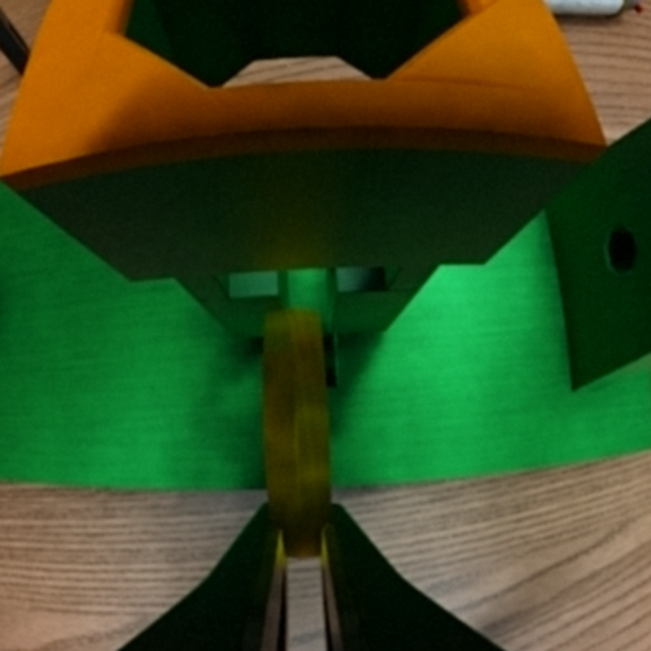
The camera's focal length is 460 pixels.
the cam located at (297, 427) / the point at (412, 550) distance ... 10 cm
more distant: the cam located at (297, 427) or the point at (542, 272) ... the point at (542, 272)
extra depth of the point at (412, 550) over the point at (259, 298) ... 5 cm
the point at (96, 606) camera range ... 13 cm
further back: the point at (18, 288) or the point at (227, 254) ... the point at (18, 288)
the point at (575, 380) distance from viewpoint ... 13 cm
